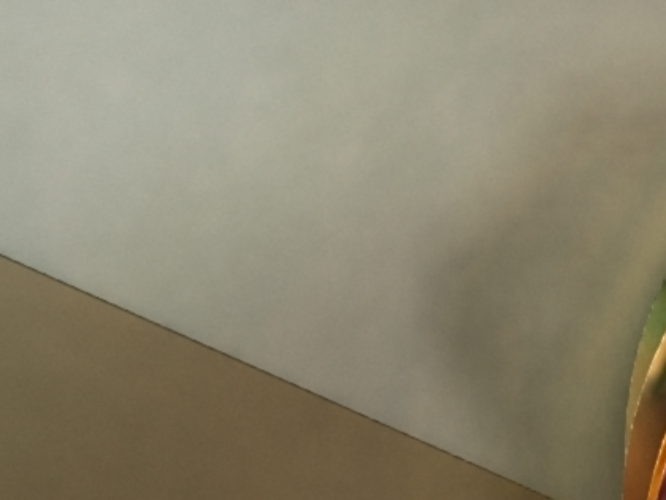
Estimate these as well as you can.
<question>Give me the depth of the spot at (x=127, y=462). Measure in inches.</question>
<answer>Roughly 10 inches</answer>
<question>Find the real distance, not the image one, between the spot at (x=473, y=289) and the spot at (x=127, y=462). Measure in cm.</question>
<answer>Roughly 5 centimeters</answer>
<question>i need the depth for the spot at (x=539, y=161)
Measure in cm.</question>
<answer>Roughly 24 centimeters</answer>
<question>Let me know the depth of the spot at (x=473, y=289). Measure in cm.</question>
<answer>Roughly 25 centimeters</answer>
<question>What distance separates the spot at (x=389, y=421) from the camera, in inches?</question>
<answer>Roughly 10 inches</answer>
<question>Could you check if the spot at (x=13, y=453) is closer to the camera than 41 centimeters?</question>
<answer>Yes</answer>
